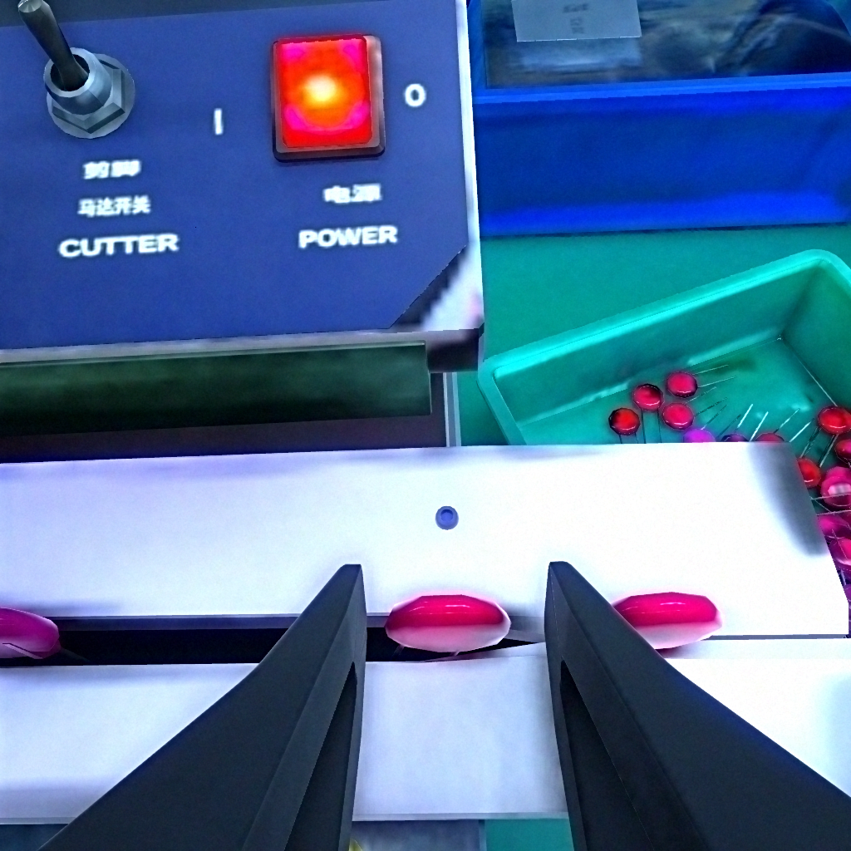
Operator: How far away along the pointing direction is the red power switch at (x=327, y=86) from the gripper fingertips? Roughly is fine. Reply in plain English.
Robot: Only counting the approach direction, the red power switch at (x=327, y=86) is forward of the fingertip plane by 7 centimetres.
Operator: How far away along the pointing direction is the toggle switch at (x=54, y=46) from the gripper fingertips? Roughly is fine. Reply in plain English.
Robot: Only counting the approach direction, the toggle switch at (x=54, y=46) is forward of the fingertip plane by 7 centimetres.
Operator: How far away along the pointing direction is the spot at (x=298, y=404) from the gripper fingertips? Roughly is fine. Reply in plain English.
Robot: Only counting the approach direction, the spot at (x=298, y=404) is forward of the fingertip plane by 6 centimetres.
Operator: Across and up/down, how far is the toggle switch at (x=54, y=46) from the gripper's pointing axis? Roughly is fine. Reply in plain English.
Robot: The alignment correction needed for the toggle switch at (x=54, y=46) in the tool frame is 8 centimetres to the left and 7 centimetres up.
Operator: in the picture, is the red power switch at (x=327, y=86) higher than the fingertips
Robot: Yes.
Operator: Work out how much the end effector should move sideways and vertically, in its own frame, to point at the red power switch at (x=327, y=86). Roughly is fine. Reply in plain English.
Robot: The in-plane displacement from the gripper axis to the red power switch at (x=327, y=86) amounts to 3 centimetres to the left and 7 centimetres up.
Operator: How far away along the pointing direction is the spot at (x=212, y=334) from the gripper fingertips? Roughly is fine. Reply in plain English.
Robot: Only counting the approach direction, the spot at (x=212, y=334) is forward of the fingertip plane by 5 centimetres.
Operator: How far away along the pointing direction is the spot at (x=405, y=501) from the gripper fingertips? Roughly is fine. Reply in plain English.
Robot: Only counting the approach direction, the spot at (x=405, y=501) is forward of the fingertip plane by 2 centimetres.
